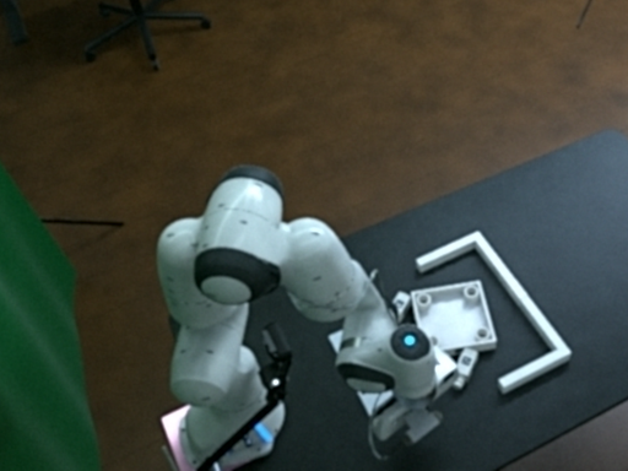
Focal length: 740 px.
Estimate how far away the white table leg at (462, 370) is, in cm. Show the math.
Physical span ≈ 9.2 cm
Edge pixels: (455, 388), (472, 350)
Span in pixels = √((472 − 455)² + (388 − 350)²) = 42 px
Depth = focal length × physical span ÷ span in pixels = 740 × 9.2 ÷ 42 = 162.1 cm
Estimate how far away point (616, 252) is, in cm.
178.9
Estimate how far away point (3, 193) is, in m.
2.341
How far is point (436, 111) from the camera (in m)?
3.239
